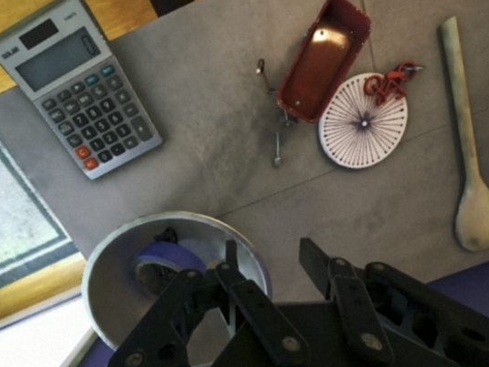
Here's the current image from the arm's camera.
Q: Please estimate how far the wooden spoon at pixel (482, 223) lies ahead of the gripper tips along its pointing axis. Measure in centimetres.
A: 10.7
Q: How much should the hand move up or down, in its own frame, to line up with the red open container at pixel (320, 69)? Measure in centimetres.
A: 15.5 up
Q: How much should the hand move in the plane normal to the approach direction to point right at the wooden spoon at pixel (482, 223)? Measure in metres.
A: 0.328 right, 0.022 down
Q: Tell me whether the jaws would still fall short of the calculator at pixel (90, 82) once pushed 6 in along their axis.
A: No.
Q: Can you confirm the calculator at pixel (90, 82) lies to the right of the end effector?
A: No.
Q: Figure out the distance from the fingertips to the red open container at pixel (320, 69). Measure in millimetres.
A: 189
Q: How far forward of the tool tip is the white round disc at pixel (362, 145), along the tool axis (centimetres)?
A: 10.5
